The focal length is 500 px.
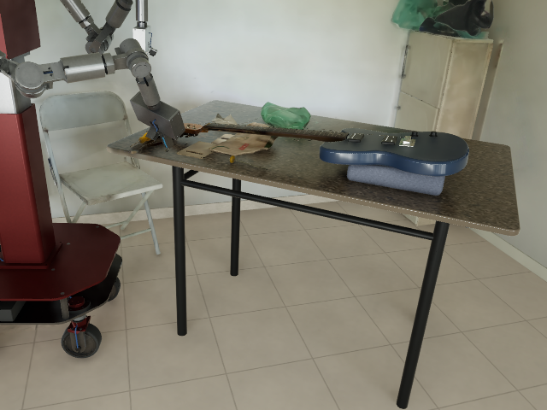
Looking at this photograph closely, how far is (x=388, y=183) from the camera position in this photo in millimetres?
1355

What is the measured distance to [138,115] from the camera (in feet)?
4.655

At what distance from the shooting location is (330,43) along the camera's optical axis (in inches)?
105.91

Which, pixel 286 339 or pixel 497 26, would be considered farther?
pixel 497 26

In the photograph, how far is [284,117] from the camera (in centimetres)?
183.6

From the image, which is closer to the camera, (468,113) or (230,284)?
(230,284)

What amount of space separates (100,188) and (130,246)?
0.491 m

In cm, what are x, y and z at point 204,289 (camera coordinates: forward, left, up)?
(219.2, 30.1, -37.2)

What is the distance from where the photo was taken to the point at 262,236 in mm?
2665

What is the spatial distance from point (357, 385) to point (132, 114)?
1.660 meters

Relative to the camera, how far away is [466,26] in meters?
2.400

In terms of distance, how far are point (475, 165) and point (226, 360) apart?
3.560 ft

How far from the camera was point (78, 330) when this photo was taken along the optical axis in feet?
5.535

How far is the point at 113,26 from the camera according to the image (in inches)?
72.84

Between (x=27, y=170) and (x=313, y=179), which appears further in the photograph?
(x=27, y=170)

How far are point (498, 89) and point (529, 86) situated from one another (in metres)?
0.197

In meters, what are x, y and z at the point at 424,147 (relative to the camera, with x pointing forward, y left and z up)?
(1.371, -0.413, 0.158)

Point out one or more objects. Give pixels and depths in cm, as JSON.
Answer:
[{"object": "folding chair", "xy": [86, 189], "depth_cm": 207.0}, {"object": "beige cover plate", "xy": [204, 149], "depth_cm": 155.9}, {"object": "guitar", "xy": [411, 159], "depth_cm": 128.3}]
